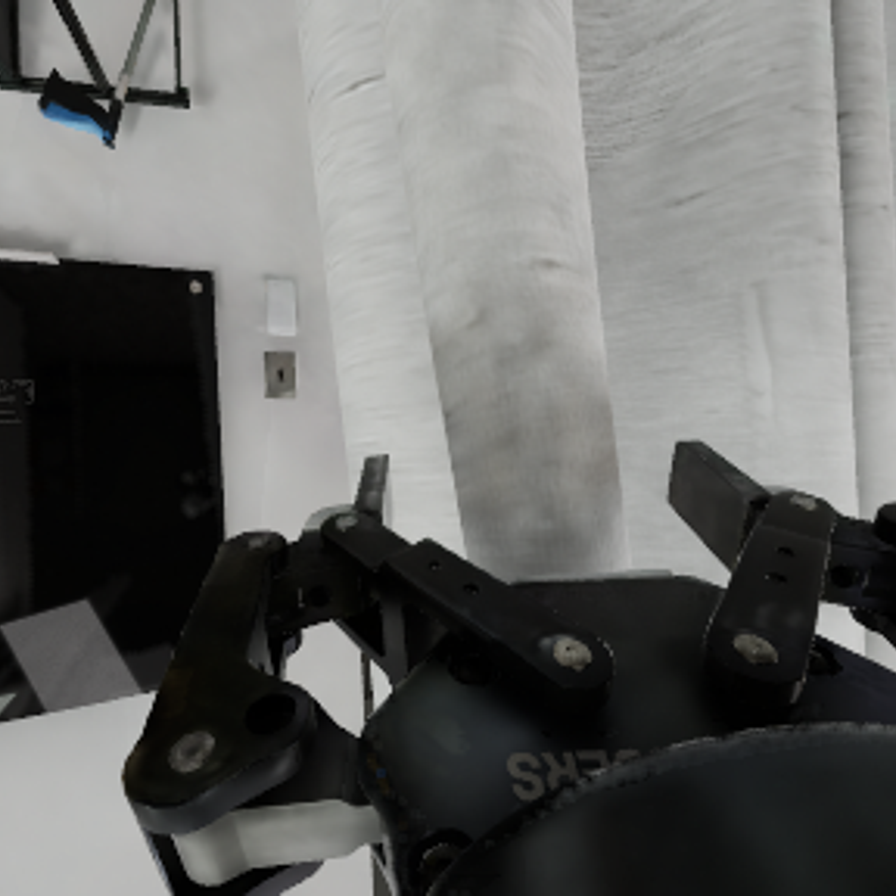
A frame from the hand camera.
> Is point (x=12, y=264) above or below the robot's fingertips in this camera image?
above
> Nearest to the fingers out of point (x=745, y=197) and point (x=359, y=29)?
point (x=745, y=197)
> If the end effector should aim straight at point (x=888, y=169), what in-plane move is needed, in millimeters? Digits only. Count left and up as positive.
[-166, +94]
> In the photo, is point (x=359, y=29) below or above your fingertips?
above
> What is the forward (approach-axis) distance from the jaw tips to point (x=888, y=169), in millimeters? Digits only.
94
